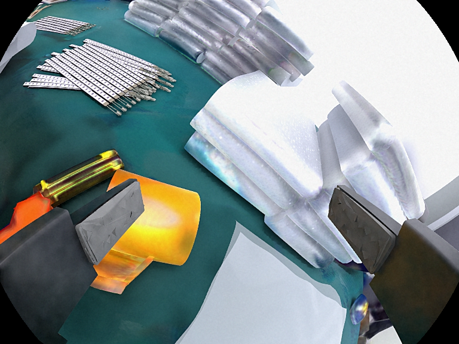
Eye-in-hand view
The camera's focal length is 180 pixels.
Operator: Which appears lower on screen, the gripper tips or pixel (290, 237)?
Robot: pixel (290, 237)
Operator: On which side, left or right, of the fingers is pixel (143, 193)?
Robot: left
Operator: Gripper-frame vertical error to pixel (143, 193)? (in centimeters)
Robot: down 2.5 centimeters
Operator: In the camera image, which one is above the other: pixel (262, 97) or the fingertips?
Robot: pixel (262, 97)
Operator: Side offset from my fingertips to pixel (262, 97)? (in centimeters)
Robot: right 4.3 centimeters
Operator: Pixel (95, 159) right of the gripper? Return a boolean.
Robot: false
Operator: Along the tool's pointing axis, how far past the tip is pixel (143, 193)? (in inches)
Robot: 2.3 inches
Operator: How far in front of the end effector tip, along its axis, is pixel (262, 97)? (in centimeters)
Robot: 23.7 centimeters
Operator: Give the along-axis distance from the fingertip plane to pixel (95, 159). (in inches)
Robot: 3.9 inches
